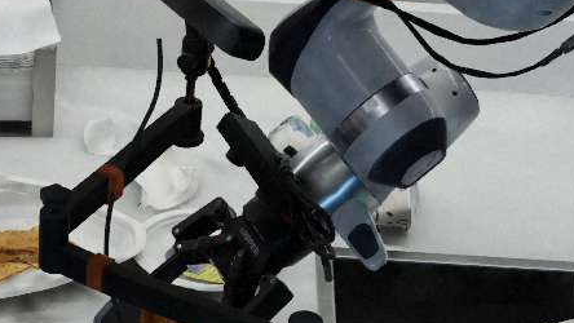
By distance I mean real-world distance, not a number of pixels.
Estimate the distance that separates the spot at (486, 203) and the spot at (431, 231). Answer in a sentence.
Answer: Measured point to point, the spot at (486, 203) and the spot at (431, 231) are 0.09m apart.
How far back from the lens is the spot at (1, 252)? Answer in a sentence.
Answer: From the viewpoint of this photo, the spot at (1, 252) is 2.86m away.
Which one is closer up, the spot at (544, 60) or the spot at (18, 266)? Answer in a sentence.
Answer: When the spot at (544, 60) and the spot at (18, 266) are compared by distance to the camera, the closer is the spot at (544, 60).
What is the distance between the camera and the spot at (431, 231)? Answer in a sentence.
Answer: The spot at (431, 231) has a depth from the camera of 2.97m.
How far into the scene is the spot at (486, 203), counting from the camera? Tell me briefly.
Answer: From the lens, the spot at (486, 203) is about 3.03m away.
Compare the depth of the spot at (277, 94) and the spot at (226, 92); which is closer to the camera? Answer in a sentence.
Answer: The nearer to the camera, of the spot at (277, 94) and the spot at (226, 92), is the spot at (226, 92).
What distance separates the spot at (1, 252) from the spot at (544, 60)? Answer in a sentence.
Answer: In the real scene, the spot at (1, 252) and the spot at (544, 60) are separated by 0.73m, point to point.
